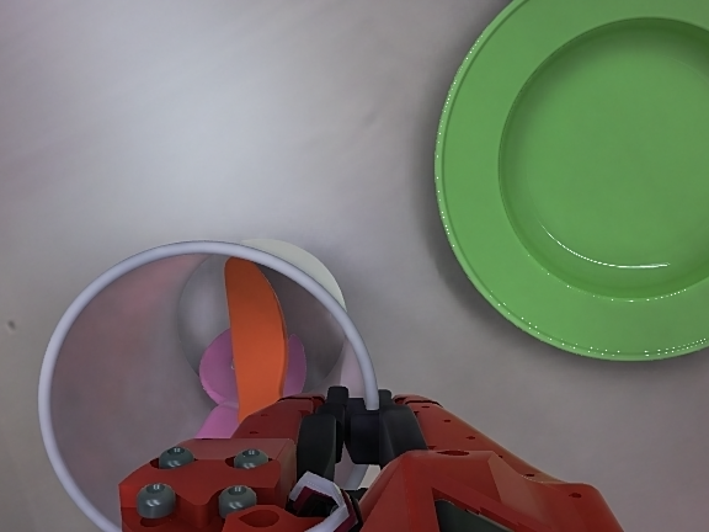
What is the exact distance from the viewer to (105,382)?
203mm

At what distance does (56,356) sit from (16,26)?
0.144 meters

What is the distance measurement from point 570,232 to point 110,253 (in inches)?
6.15

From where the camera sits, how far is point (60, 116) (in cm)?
27.4

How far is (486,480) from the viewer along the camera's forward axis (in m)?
0.104

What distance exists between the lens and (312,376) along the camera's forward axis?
25.4 cm

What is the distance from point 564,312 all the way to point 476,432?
0.390 ft

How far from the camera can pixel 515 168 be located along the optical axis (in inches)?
10.58

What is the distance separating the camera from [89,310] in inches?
7.01

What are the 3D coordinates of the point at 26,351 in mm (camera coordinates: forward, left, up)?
(291, 116, -30)

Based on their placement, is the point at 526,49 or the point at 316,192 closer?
the point at 526,49

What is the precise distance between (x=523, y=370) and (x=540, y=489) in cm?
17.2

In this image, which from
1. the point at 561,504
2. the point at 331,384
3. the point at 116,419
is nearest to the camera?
the point at 561,504

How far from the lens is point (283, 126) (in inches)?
10.70

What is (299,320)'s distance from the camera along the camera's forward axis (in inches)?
9.89

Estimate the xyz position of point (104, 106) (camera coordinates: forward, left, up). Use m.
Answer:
(0.273, 0.083, 0.053)

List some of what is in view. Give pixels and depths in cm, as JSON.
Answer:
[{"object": "orange knife", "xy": [266, 357], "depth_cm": 21.3}]

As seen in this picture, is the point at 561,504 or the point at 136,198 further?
the point at 136,198
